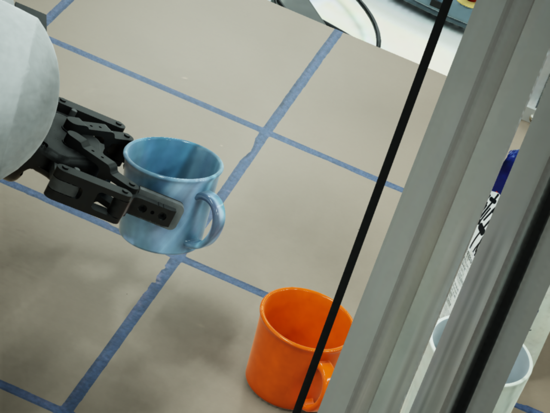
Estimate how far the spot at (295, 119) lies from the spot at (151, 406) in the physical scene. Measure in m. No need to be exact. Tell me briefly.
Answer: Best guess: 0.5 m.
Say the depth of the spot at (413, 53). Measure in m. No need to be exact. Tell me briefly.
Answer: It's roughly 2.3 m from the lens.
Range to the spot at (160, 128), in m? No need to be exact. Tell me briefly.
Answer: About 1.8 m from the camera.
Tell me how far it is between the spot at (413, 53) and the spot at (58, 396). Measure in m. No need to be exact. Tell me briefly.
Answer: About 0.9 m apart.
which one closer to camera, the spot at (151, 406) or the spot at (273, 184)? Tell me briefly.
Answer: Closer: the spot at (151, 406)
